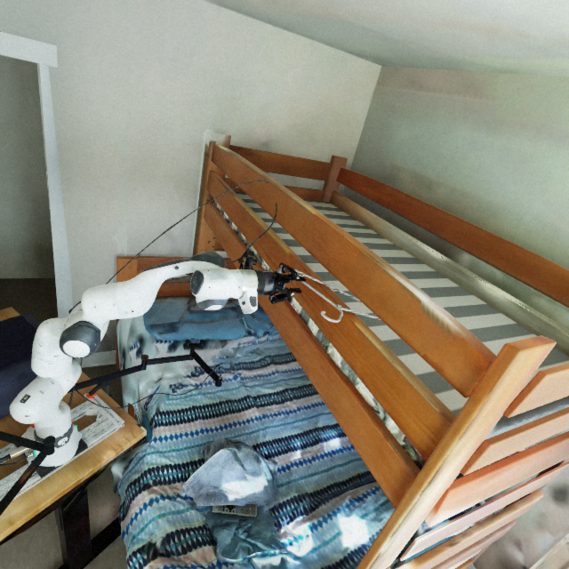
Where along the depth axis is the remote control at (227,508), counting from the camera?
approximately 1.43 m
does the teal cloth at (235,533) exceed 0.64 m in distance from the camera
yes
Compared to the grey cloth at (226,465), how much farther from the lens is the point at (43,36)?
approximately 0.26 m
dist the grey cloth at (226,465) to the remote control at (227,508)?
approximately 0.17 m
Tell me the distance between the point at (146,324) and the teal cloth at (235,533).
approximately 1.36 m
